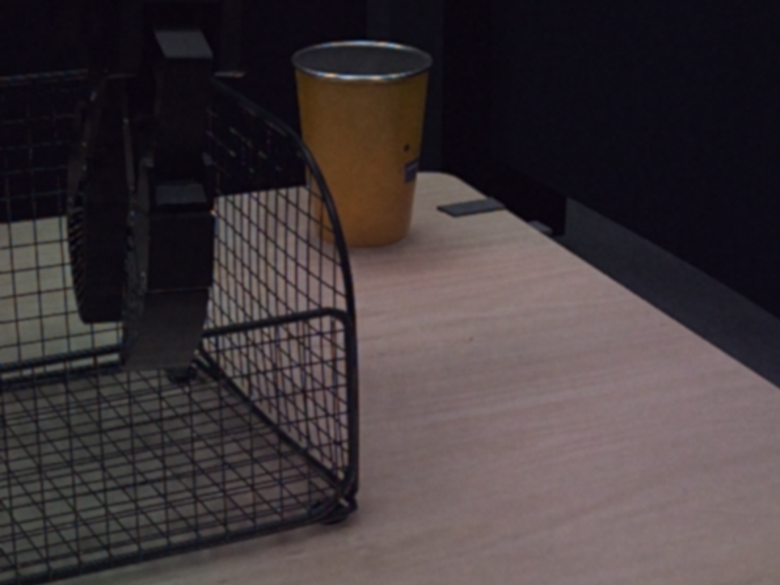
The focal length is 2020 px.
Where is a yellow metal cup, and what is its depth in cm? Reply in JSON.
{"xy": [346, 112], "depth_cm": 119.0}
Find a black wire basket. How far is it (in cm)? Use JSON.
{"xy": [333, 510], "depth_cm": 88.5}
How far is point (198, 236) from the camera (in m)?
0.755
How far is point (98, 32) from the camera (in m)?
0.738
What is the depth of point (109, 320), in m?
0.833
